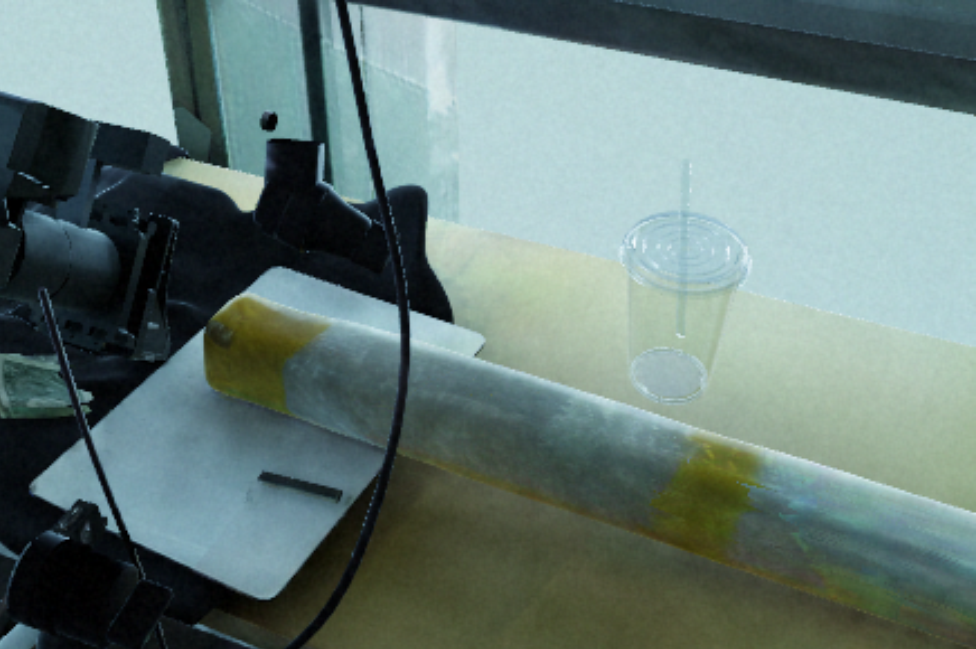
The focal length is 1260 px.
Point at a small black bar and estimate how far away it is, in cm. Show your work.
Location: (267, 480)
Endpoints: (258, 476), (340, 497)
Span in pixels = √((340 − 258)² + (497 − 476)²) = 85 px
True span ≈ 5.8 cm
Distance from the camera = focal length × true span ÷ span in pixels = 1260 × 5.8 ÷ 85 = 86.0 cm
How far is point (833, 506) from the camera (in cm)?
73.9
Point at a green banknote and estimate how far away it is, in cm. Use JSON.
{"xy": [36, 388], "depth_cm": 92.5}
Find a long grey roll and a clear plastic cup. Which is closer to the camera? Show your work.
Long grey roll: pixel (565, 464), depth ≈ 78.5 cm
Clear plastic cup: pixel (668, 334), depth ≈ 87.2 cm
Comparison: 78.5 < 87.2
Closer to the camera: long grey roll
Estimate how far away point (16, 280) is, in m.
0.755
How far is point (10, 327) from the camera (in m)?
0.987
